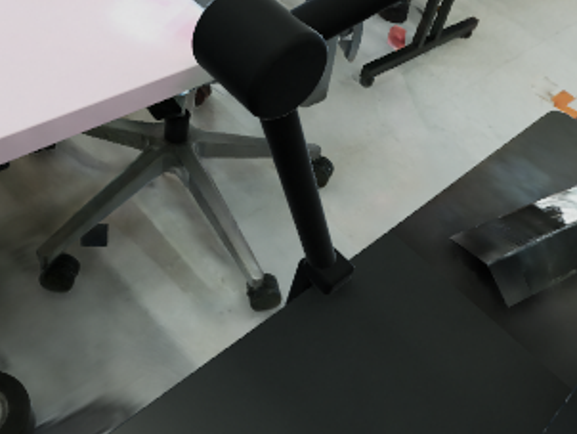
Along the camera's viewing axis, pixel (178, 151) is 138.4 cm out.
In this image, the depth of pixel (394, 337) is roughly 43.6 cm.
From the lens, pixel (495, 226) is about 49.9 cm away.
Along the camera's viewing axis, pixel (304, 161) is 34.5 cm out.
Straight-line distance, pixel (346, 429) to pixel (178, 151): 105.5 cm.
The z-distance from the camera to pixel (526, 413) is 41.8 cm.
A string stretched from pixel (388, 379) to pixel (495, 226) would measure 15.4 cm.
